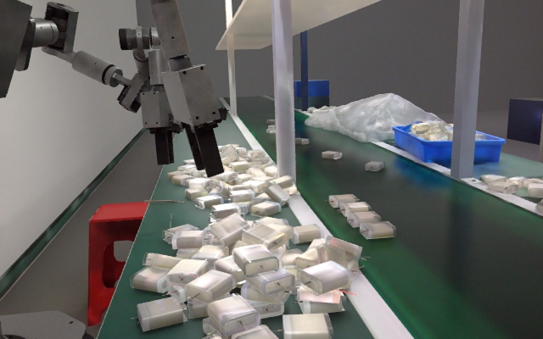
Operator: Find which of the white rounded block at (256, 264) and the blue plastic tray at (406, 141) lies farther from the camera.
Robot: the blue plastic tray
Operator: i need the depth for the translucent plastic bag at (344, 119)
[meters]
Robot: 2.11m
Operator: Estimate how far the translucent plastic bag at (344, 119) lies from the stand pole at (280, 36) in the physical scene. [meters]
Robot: 1.13m
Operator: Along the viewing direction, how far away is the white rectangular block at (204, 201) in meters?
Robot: 0.98m
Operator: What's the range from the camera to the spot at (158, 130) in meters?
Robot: 1.12m
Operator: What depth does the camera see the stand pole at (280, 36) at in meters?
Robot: 1.02m
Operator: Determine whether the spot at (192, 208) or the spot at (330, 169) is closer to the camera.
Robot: the spot at (192, 208)
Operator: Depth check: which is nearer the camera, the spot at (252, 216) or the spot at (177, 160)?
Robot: the spot at (252, 216)
